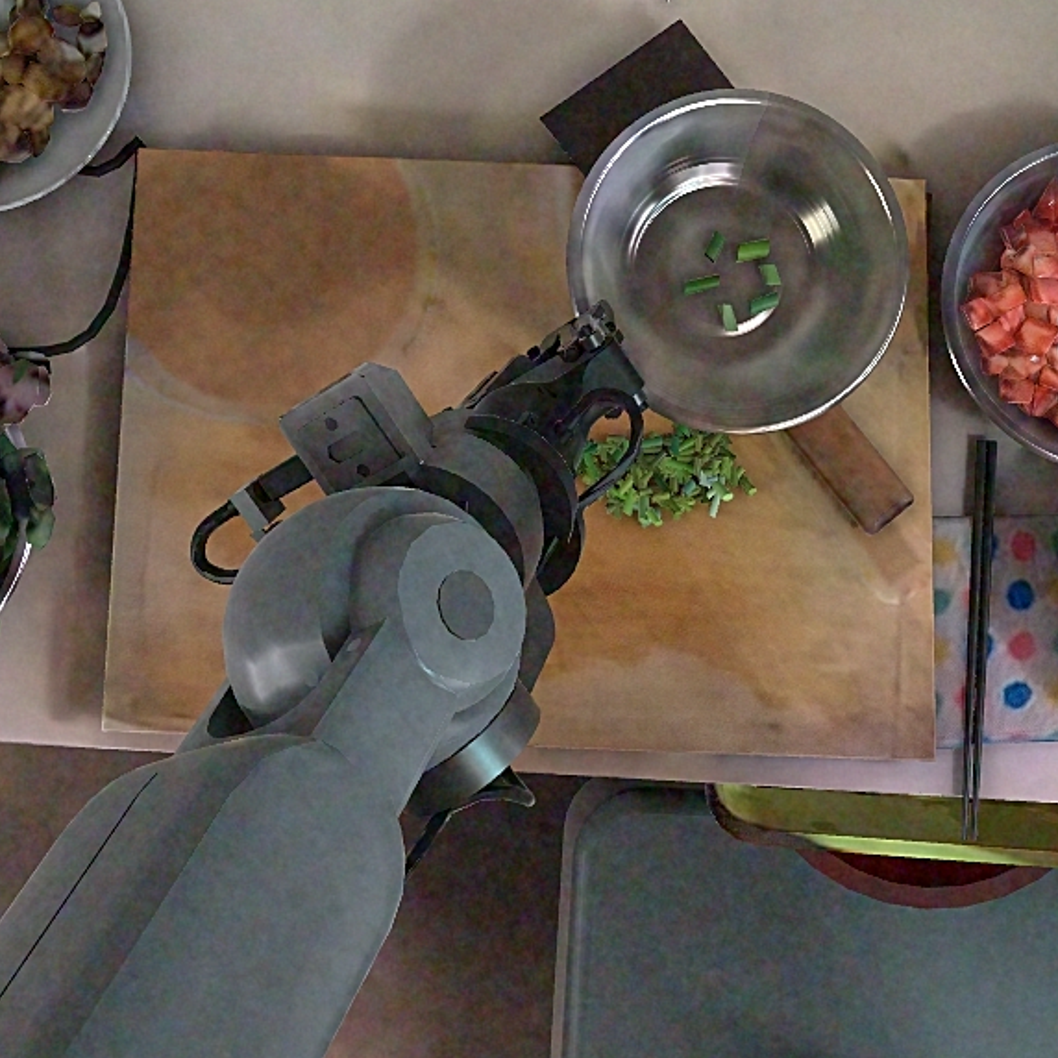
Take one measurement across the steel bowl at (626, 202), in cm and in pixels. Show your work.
True size ≈ 16.6 cm
Edges: (635, 122), (848, 395)
Size in pixels = √((848 − 635)² + (395 − 122)²) = 346 px
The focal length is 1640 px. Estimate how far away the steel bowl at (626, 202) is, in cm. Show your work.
Distance from the camera = focal length × true size ÷ size in pixels = 1640 × 16.6 ÷ 346 = 78.7 cm
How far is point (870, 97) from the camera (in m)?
0.952
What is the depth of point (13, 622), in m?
0.884
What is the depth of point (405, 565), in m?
0.502
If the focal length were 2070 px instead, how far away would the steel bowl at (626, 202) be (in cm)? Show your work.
Distance from the camera = focal length × true size ÷ size in pixels = 2070 × 16.6 ÷ 346 = 99.3 cm
